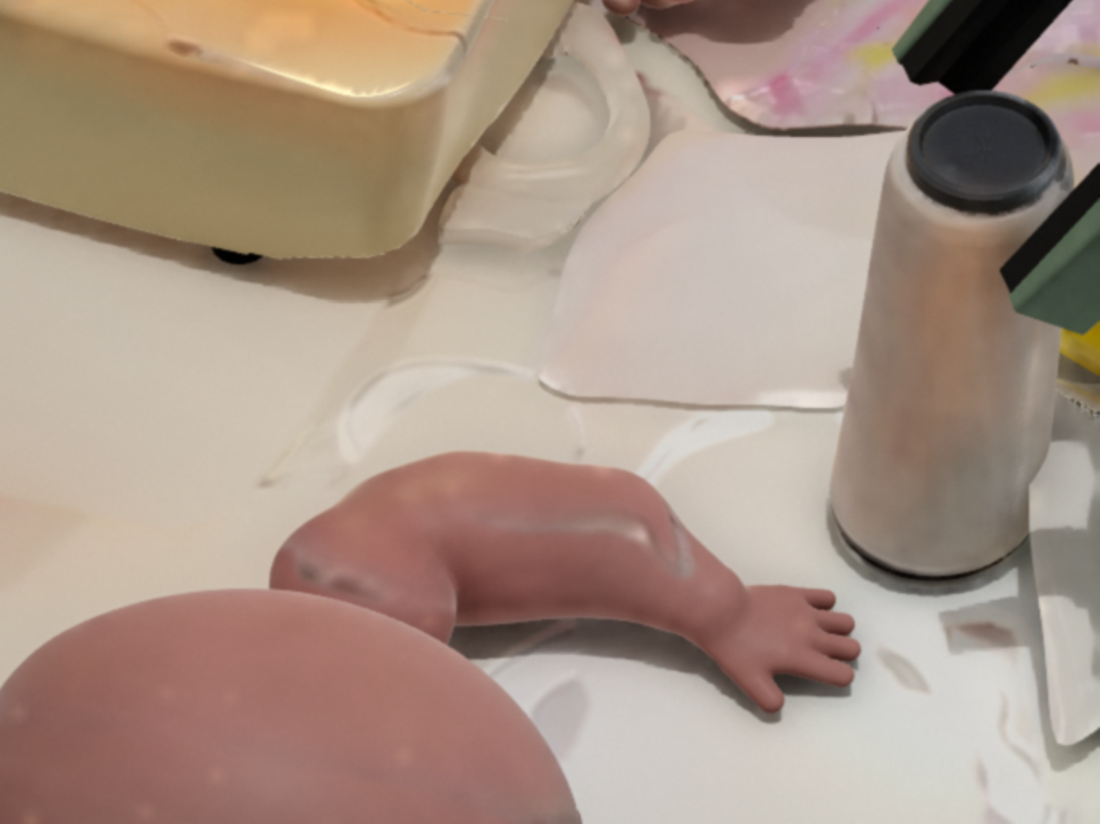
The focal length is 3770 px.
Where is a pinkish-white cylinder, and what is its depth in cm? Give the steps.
Location: (970, 199)
Opposite edges: (859, 322), (1059, 357)
Span in the image = √((1059 - 859)² + (357 - 322)²) = 203 px
True span ≈ 4.8 cm
Depth = focal length × true span / span in the image = 3770 × 4.8 / 203 = 89.1 cm
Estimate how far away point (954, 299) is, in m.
0.855
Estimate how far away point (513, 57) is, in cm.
101.5
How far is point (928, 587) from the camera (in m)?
0.926
